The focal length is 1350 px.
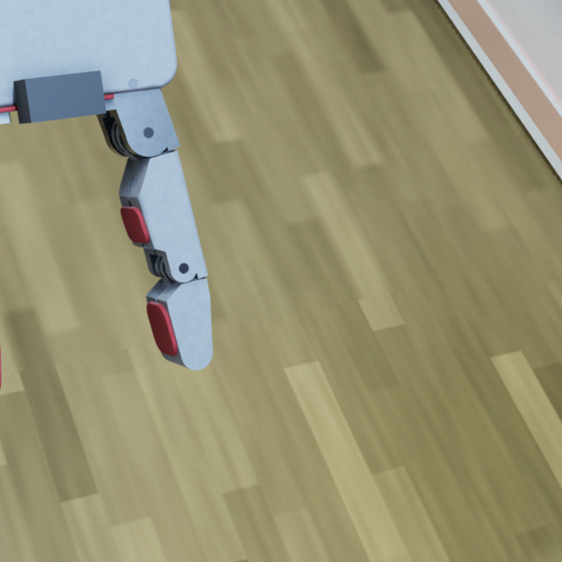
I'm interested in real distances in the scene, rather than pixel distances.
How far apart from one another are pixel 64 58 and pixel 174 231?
11.1 centimetres

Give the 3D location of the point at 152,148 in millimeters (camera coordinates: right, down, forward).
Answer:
(-70, -72, 735)

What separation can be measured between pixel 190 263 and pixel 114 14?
0.463ft

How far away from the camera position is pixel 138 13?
72.3 cm

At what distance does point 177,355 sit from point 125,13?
191 mm

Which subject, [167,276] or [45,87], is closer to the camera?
[45,87]

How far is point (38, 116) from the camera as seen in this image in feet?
2.234

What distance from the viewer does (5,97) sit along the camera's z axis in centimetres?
69.6

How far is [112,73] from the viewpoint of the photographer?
28.32 inches

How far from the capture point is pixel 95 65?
715 millimetres

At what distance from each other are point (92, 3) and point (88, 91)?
0.054 metres

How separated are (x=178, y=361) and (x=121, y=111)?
0.144m

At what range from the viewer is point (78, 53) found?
71.1 centimetres

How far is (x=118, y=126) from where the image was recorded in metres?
0.731

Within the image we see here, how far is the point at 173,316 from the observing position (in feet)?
2.459

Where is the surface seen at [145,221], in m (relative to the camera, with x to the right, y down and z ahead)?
(-0.074, -0.032, 0.738)

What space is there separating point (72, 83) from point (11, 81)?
0.035 meters

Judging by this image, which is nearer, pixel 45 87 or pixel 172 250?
pixel 45 87

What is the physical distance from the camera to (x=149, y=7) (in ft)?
2.379

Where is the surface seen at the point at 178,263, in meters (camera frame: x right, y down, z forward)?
(-0.057, -0.010, 0.747)

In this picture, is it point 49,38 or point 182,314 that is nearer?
point 49,38
